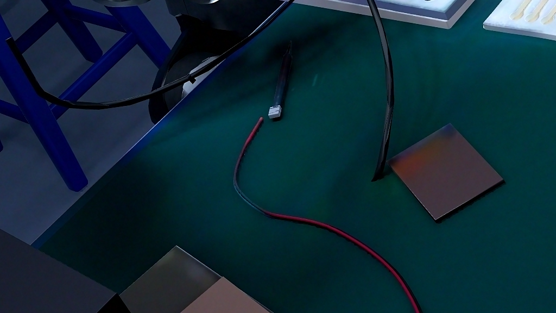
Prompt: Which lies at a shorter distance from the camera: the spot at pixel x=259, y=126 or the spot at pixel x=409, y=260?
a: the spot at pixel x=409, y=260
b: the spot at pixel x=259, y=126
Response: a

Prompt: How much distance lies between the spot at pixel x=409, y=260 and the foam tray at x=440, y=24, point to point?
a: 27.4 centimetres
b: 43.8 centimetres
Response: a

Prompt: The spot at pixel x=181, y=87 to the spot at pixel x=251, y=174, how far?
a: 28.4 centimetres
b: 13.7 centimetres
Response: a

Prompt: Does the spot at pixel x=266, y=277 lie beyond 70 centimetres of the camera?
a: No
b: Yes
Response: b

